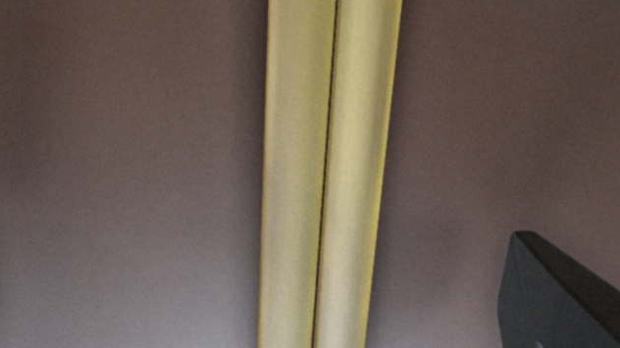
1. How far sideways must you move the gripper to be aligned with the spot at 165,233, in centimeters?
1.1cm to the left.
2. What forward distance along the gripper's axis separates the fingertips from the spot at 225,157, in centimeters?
About 0.6cm, forward only.
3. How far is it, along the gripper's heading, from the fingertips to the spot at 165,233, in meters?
0.006m.
